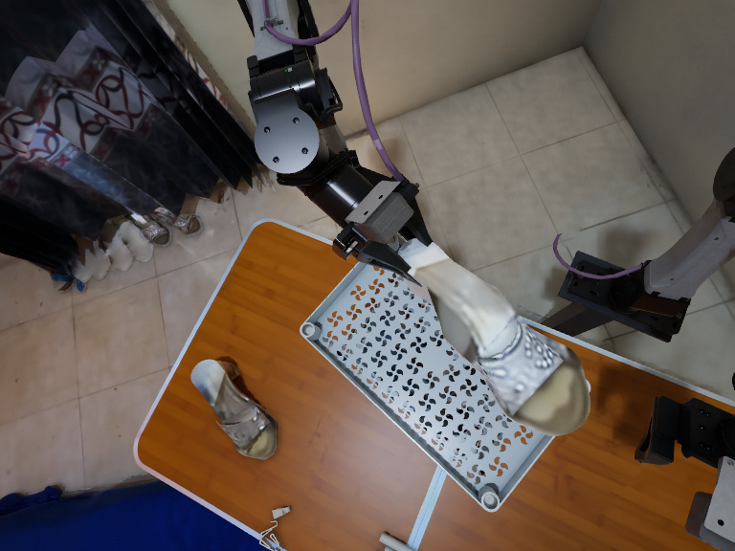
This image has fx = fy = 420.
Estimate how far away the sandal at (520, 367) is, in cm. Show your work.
Actual size ≈ 20.3 cm
Opposite edges: (422, 286), (584, 420)
Size in the image = √((584 - 422)² + (420 - 286)²) = 210 px
Depth = focal length · actual size / size in the image = 420 · 20.3 / 210 = 40.6 cm
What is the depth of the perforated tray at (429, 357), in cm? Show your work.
Actual size ≈ 33.8 cm
Opposite edges: (334, 289), (526, 472)
Size in the image = √((526 - 334)² + (472 - 289)²) = 265 px
Depth = focal length · actual size / size in the image = 420 · 33.8 / 265 = 53.6 cm
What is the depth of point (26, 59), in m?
1.07
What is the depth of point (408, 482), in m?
0.79
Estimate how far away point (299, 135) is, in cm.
35.8
